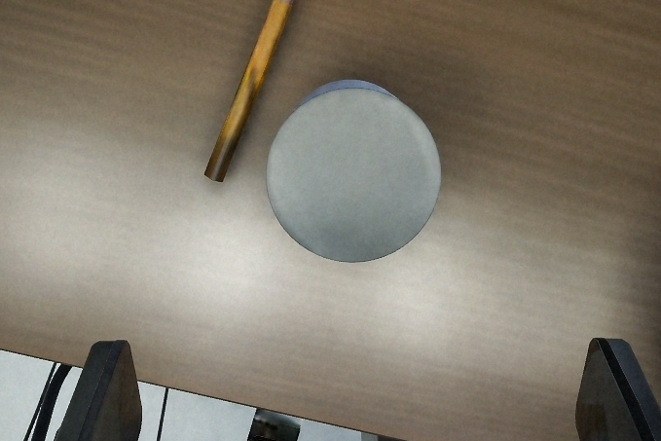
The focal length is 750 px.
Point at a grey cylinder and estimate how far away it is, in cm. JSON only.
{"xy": [361, 199], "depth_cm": 18.5}
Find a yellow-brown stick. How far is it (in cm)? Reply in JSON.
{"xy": [255, 65], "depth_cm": 23.0}
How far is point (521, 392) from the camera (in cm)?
26.8
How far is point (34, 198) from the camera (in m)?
0.249
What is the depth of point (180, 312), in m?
0.260
